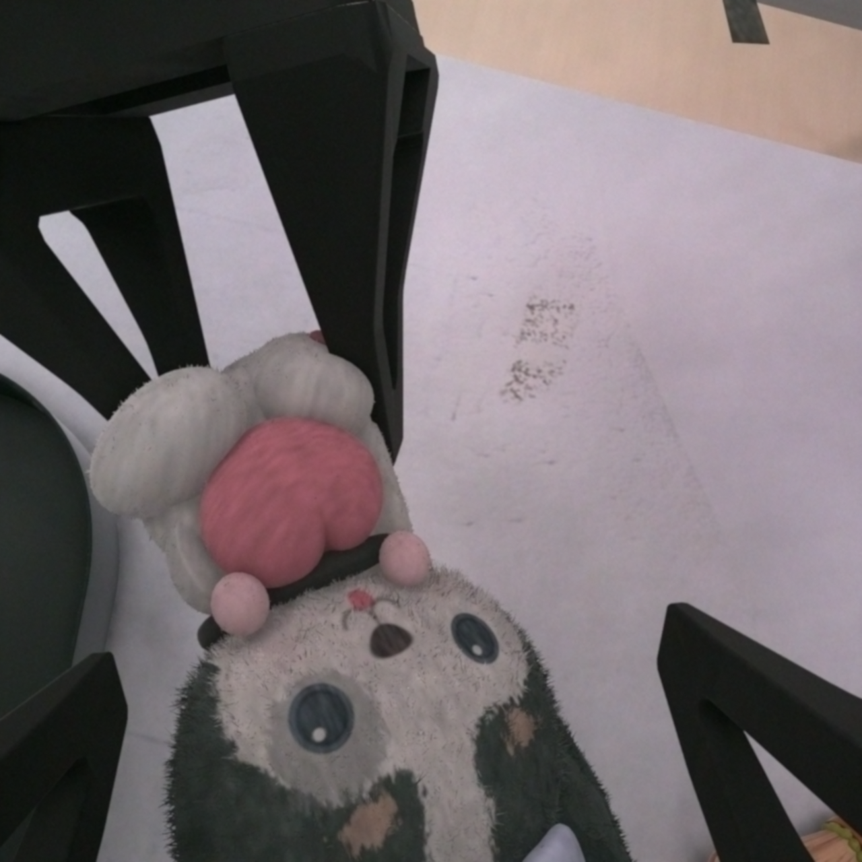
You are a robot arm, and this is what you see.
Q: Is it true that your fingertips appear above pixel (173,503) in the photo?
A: no
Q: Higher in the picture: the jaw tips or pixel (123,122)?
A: pixel (123,122)
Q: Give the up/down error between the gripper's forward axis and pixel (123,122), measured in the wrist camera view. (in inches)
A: up 3.0
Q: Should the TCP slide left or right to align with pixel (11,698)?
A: left
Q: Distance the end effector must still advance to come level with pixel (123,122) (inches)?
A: 2.9
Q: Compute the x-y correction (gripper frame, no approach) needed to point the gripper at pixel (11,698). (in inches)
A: left 5.0; down 3.9
